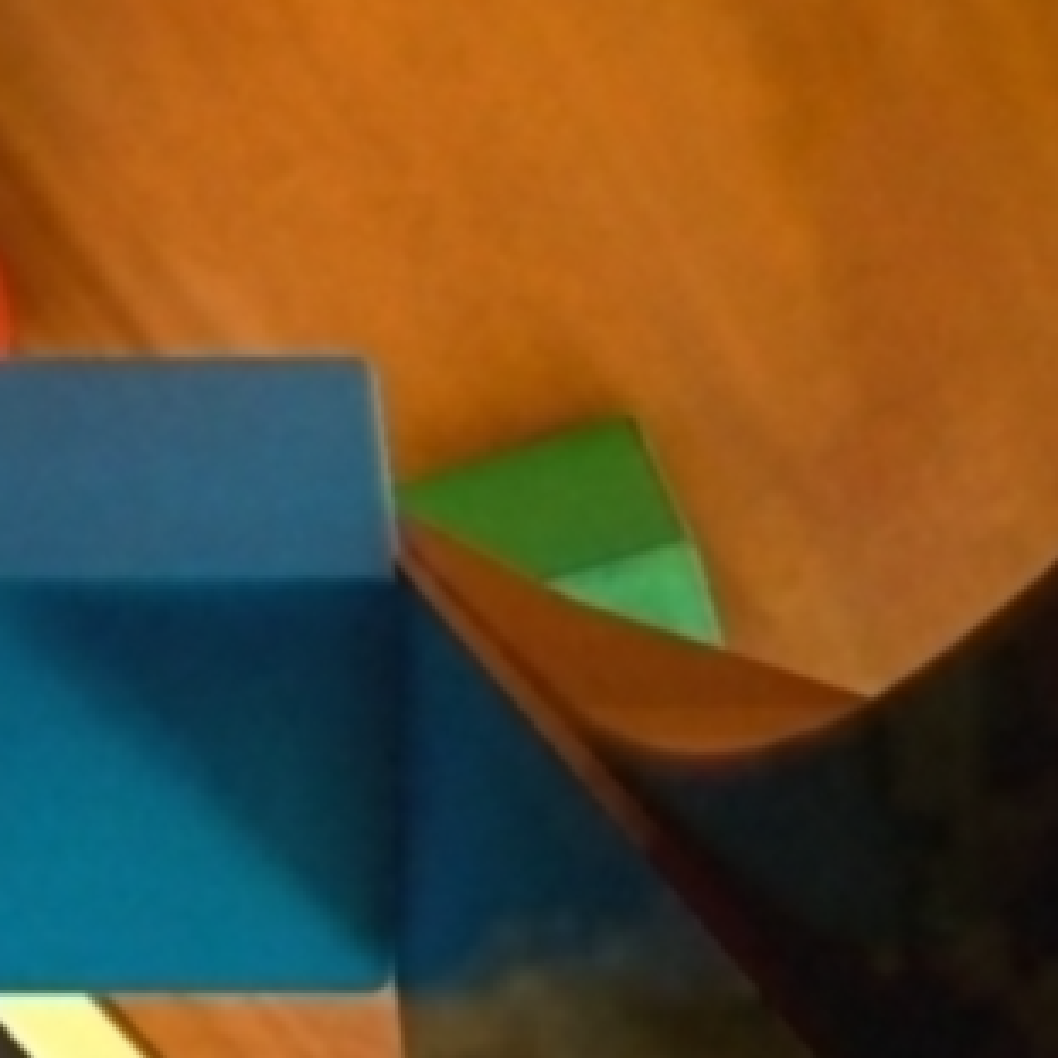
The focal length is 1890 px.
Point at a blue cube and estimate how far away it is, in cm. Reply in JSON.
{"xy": [151, 573], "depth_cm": 10.0}
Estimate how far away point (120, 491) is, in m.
0.108
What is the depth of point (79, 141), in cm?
19.8
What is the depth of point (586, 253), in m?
0.204
